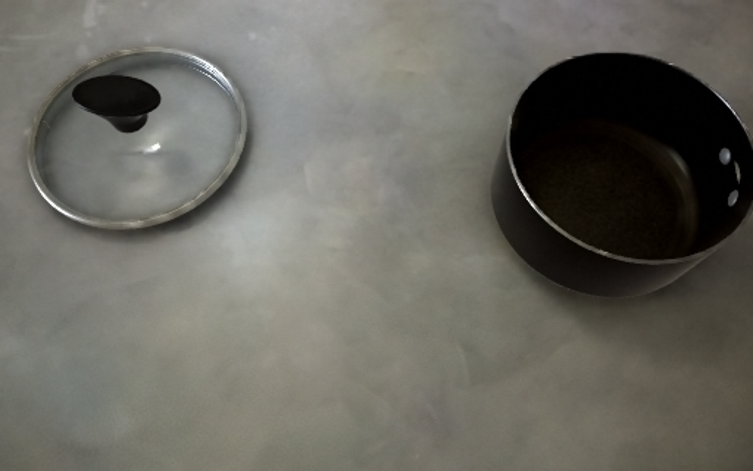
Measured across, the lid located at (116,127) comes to 17 cm.
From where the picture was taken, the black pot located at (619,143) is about 48 cm away.
